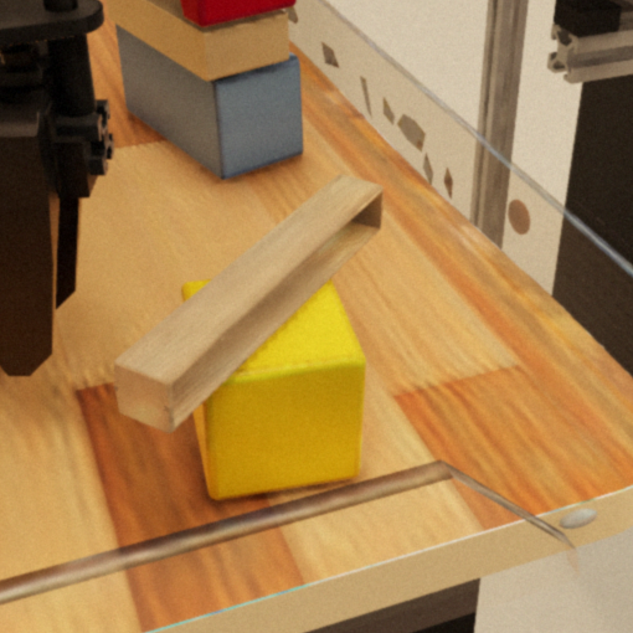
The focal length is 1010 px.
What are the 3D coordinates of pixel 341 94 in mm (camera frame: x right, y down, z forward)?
(8, -72, 327)

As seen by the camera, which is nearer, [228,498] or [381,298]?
[228,498]

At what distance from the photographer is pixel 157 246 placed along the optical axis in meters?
0.252

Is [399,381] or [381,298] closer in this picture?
[399,381]

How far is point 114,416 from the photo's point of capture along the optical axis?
0.200 meters

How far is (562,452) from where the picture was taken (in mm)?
190

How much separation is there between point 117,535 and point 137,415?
0.110 feet

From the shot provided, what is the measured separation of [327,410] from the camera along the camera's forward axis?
0.171 m

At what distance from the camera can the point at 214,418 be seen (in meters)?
0.167

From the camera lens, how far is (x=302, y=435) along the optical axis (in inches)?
6.83

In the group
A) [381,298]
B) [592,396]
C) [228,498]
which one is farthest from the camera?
[381,298]

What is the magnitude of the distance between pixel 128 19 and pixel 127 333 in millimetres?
110

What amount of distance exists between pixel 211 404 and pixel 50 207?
0.041 metres

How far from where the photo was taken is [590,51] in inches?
16.20

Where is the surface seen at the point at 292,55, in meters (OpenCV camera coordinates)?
(-0.007, -0.071, 0.274)

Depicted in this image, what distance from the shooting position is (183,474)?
0.186 meters

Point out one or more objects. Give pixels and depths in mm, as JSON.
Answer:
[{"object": "long rectangular block", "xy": [201, 338], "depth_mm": 152}, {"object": "yellow cube", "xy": [279, 397], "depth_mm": 167}]

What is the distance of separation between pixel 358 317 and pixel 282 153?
77 mm
